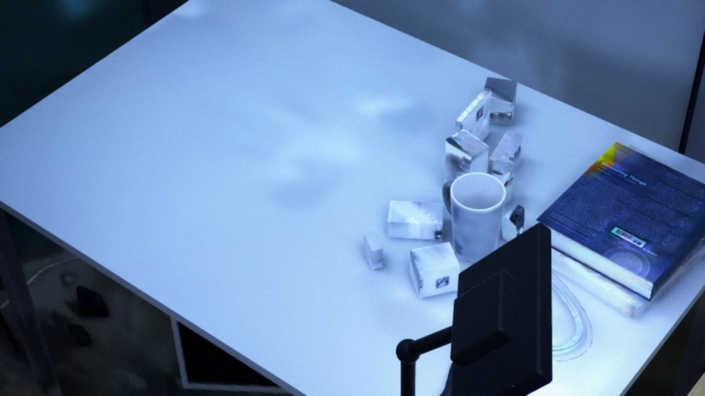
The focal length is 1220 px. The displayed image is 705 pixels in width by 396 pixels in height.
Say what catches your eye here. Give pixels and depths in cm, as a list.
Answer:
- black stand (409, 346): 142.5 cm
- small white block (372, 247): 192.4 cm
- dark blue book (624, 241): 187.9 cm
- white printed box (432, 275): 187.3 cm
- tall mug (475, 212): 186.0 cm

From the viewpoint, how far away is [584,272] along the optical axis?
189.5 centimetres

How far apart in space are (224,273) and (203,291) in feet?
0.160

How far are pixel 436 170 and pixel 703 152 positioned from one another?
76.2 centimetres

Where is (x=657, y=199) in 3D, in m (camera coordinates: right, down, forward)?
(0.488, 0.003, 1.943)

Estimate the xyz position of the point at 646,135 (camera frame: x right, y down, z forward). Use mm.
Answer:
(648, -137, 2678)

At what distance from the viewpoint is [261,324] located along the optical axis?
187.5cm

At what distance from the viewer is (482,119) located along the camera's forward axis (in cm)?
212.4

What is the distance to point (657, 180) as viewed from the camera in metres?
1.975

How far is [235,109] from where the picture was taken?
2.249 metres

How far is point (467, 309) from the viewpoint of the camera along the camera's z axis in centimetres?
135.9

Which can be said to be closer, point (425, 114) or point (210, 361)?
point (425, 114)

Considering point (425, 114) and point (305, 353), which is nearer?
point (305, 353)

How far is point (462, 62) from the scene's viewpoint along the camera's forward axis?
7.652 ft

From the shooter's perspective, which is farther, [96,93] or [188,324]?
[96,93]

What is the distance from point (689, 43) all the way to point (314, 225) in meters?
0.935

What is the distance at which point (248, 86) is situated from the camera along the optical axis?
90.40 inches

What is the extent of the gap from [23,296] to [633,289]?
1.204 metres
